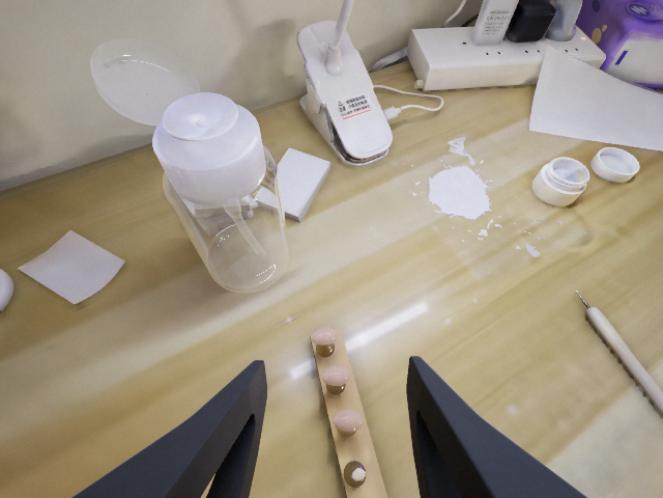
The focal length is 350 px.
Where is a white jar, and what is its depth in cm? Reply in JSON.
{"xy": [555, 178], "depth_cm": 26.6}
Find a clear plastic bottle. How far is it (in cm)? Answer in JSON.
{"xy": [209, 193], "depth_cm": 15.4}
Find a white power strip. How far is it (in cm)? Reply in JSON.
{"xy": [435, 50], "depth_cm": 34.9}
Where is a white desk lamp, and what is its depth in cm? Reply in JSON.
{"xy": [352, 98], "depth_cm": 29.0}
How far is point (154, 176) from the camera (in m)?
0.29
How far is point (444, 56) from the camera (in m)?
0.34
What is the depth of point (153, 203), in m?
0.27
